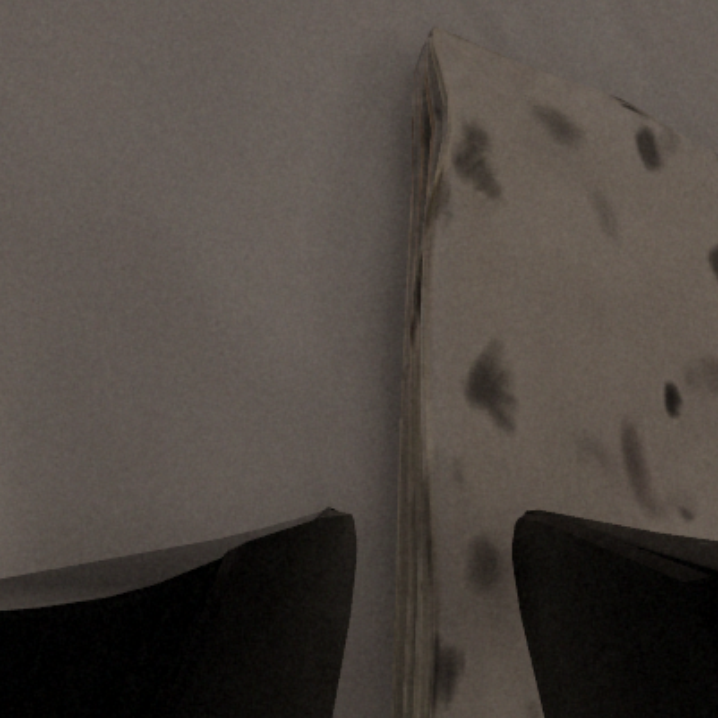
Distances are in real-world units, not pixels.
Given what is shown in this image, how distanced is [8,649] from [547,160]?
0.17 m

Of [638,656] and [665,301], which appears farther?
[665,301]

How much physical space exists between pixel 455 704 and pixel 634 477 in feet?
0.25

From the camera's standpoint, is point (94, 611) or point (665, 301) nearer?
point (94, 611)

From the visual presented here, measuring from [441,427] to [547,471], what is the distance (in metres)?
0.03

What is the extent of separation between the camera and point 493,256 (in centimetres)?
12.2

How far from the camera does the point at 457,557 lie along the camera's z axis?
88 millimetres

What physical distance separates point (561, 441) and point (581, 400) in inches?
0.57

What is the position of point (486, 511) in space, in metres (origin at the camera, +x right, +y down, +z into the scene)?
(0.029, 0.034, 0.094)

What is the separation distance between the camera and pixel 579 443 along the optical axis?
0.363ft

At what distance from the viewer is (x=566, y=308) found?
123mm

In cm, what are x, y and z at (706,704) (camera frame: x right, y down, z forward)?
(2.3, 2.2, 2.3)

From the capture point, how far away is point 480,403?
0.10m

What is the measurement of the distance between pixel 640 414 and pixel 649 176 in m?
0.09

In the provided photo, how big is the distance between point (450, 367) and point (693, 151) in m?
0.14

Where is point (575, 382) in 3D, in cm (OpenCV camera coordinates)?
(5.9, 0.7, 11.7)

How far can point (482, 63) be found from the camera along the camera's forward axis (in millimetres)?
157

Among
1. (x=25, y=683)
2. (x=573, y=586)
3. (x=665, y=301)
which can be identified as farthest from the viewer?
(x=665, y=301)

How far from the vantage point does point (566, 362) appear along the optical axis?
0.385 ft

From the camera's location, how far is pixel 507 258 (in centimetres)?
12.3

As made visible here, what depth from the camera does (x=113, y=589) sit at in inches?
1.12

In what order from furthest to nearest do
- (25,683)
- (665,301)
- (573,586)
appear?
(665,301) > (573,586) > (25,683)
